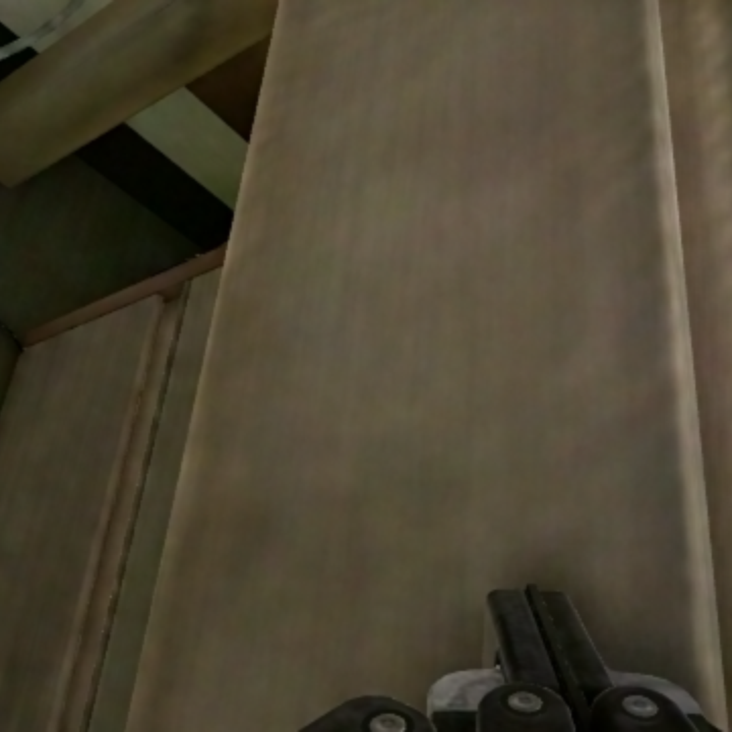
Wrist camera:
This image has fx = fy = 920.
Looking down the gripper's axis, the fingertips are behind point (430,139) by 11.9 cm.
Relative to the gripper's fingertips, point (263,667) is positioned 5.2 cm left, 2.8 cm down and 4.2 cm forward.
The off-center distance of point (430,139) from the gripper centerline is 1.0 cm left.
